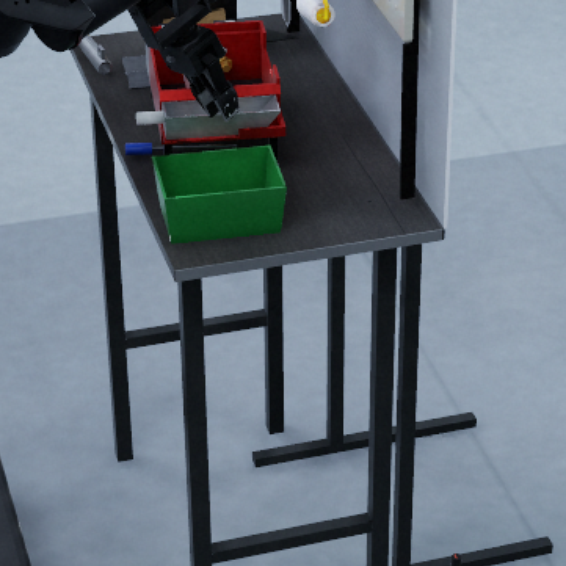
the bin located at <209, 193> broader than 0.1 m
Yes.
